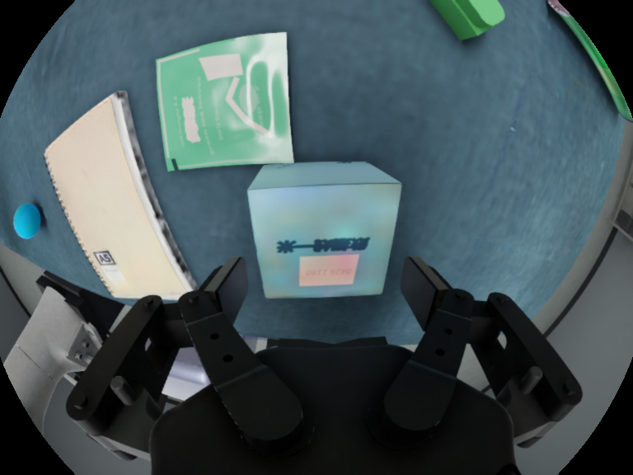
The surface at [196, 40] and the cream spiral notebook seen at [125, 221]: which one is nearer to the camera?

The surface at [196, 40].

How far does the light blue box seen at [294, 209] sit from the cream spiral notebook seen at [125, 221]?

17.7cm.

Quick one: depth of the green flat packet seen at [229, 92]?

12.4cm.

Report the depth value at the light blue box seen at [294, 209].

11.0cm.

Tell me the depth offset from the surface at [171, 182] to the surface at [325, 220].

-4.8cm.

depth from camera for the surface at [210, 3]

9.0cm.

